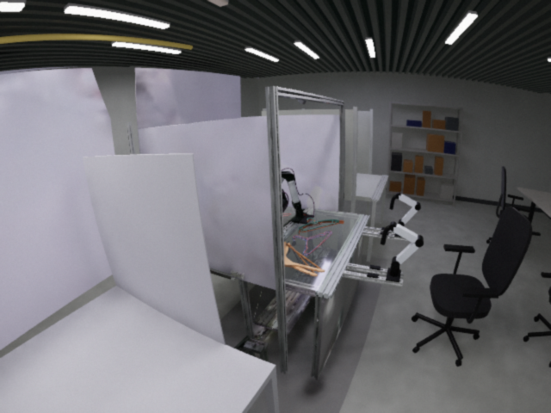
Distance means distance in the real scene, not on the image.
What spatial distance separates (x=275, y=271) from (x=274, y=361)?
2.877ft

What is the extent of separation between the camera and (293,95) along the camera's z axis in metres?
1.238

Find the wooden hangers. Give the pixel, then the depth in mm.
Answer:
(287, 261), 1597 mm

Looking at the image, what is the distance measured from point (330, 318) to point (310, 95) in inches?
52.48

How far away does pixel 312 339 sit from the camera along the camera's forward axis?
6.344ft

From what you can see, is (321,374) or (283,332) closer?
(283,332)

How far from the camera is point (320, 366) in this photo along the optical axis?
155.4 cm

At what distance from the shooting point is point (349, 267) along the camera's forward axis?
5.150 feet

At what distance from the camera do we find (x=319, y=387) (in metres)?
1.496

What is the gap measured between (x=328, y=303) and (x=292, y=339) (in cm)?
74.9

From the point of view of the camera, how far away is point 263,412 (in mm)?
1332

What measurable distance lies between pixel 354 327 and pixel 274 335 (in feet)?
2.166

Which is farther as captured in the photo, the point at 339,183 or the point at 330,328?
the point at 339,183

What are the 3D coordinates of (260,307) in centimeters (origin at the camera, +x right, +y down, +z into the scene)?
(-13.6, 91.6, 233.6)

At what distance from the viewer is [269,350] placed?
1845 mm

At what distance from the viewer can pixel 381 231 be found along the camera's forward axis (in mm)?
2011

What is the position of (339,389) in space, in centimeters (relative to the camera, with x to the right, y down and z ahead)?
(42.1, 120.2, 146.5)
